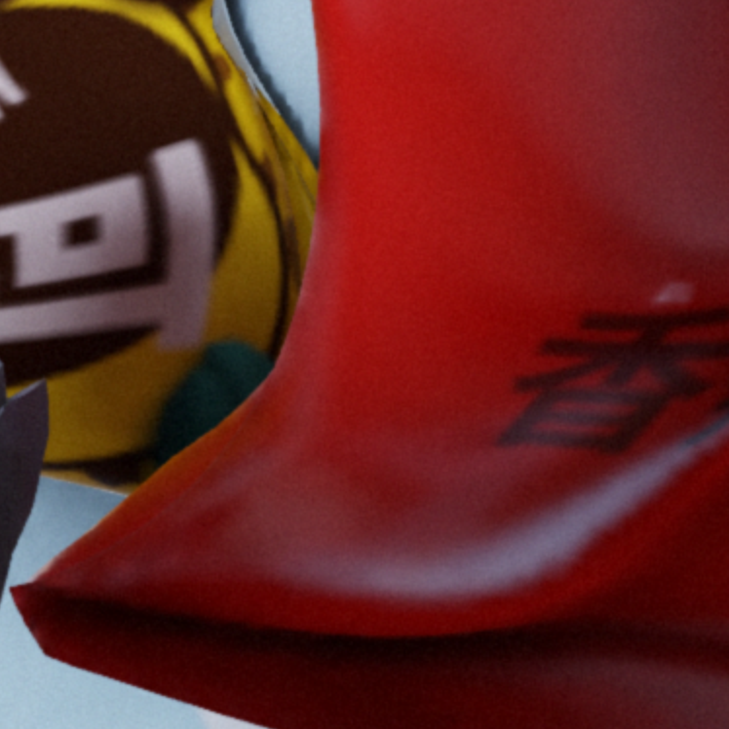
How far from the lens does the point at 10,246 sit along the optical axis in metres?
0.138

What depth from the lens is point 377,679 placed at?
0.146 metres

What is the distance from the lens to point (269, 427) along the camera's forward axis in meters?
0.110

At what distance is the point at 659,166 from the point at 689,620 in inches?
2.96

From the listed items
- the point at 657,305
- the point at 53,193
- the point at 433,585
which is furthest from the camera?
the point at 53,193

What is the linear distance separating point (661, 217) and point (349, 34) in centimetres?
2.6

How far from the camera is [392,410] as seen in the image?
0.100 meters

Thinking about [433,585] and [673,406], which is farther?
[433,585]

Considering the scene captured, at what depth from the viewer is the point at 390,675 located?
0.482 feet

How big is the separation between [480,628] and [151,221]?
0.054m

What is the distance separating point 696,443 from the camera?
0.098m

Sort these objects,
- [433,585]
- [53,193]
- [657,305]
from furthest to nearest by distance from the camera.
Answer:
1. [53,193]
2. [433,585]
3. [657,305]

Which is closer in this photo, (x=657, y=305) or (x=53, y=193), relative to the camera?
(x=657, y=305)

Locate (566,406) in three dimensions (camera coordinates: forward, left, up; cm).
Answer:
(9.4, -1.3, -0.3)

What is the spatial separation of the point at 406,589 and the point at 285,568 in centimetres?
1.1

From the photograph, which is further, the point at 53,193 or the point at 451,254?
the point at 53,193

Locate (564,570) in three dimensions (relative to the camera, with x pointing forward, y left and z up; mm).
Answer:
(118, -16, -17)

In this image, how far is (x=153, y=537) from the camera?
125 mm

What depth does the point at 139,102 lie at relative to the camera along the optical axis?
14.7 centimetres

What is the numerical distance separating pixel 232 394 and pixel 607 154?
0.072m

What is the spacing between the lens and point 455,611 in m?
0.126

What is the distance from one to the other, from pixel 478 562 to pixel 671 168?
0.117ft

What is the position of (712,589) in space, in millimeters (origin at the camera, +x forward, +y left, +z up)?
(149, -36, -23)
